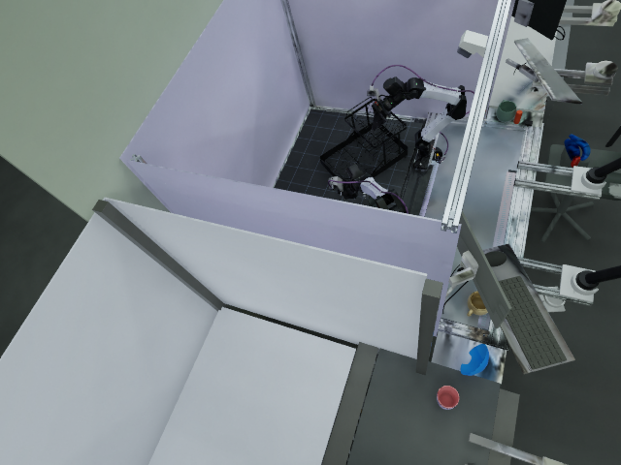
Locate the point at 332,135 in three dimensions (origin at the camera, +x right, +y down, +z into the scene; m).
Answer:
(0.130, -0.580, 2.502)

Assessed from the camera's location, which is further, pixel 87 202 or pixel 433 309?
pixel 87 202

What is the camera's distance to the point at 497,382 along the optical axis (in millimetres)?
1698

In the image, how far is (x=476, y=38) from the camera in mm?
1250

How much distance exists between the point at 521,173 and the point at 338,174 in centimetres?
94.0

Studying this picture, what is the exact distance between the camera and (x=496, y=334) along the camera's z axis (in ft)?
5.859

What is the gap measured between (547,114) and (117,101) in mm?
2275

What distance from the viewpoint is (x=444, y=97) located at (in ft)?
6.212

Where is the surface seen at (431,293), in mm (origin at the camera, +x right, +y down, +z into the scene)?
(276, 138, 960)

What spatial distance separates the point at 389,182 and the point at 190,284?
45.40 inches

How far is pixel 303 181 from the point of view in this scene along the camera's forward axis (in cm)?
237.9

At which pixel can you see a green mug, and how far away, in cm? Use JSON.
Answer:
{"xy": [506, 115], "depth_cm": 223.2}

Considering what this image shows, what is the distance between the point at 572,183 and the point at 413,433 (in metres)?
1.369

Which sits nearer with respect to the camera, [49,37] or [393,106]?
[49,37]

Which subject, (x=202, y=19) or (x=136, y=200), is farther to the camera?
(x=202, y=19)

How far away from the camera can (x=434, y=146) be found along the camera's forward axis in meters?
2.312

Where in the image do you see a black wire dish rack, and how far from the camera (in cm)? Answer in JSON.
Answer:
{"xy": [326, 154], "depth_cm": 236.2}

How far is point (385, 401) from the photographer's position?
1.743 m

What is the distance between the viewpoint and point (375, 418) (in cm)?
172.2
